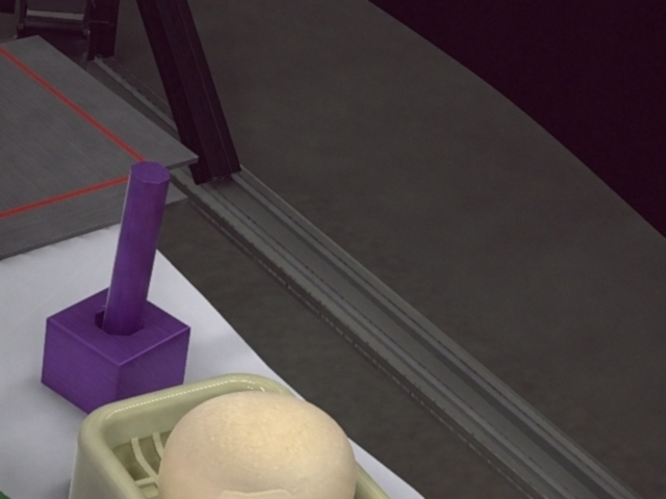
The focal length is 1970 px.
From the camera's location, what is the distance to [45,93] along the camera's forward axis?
37.05 inches

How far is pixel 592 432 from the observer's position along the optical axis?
180.0 centimetres

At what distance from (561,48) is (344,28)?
1.035 ft

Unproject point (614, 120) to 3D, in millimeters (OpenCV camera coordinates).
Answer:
(307, -141, 2149)

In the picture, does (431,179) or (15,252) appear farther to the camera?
(431,179)

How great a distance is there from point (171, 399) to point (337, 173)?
142.5 centimetres

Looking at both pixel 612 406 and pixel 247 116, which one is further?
pixel 247 116

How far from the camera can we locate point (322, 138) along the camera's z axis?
218.1cm

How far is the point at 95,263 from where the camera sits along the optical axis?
2.731ft

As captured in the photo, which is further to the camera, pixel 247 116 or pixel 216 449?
pixel 247 116

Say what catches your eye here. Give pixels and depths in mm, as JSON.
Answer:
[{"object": "purple rod", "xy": [130, 314], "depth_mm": 734}]

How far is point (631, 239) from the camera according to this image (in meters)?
2.10

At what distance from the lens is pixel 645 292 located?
201.5 centimetres

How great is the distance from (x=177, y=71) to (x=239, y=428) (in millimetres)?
1371

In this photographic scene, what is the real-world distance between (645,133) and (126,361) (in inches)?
57.37

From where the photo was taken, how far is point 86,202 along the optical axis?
34.07 inches

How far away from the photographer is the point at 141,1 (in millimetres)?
2027

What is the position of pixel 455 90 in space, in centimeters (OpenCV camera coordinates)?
(14.4, -18.7, 232.6)
